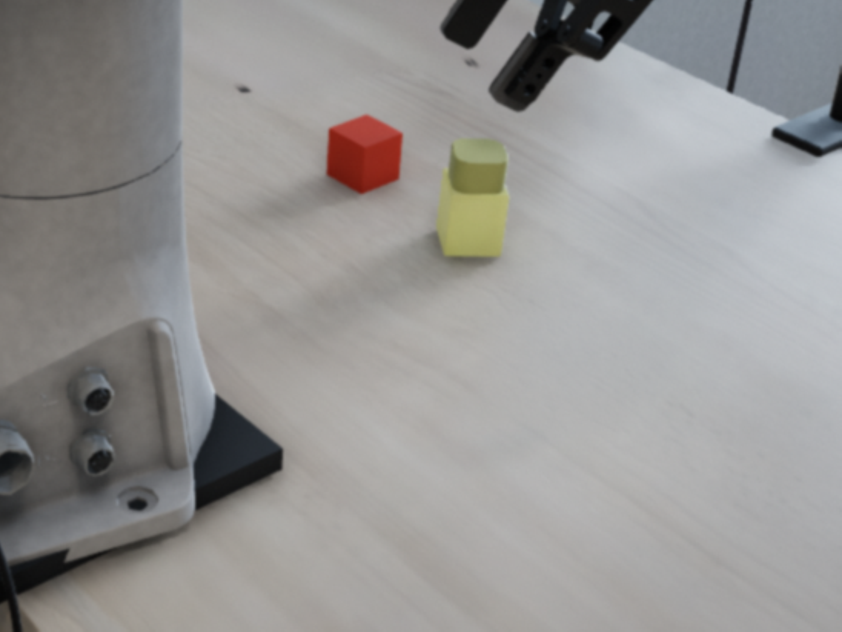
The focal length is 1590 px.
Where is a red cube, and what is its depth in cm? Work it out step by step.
Location: (352, 162)
Opposite edges: (327, 150), (400, 156)
Apparent size = √((400 − 327)² + (156 − 150)²) = 73 px
Real size ≈ 4.2 cm
Depth = focal length × real size / apparent size = 1590 × 4.2 / 73 = 91.5 cm
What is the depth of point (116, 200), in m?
0.60
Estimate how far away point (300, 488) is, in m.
0.68
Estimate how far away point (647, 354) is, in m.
0.78
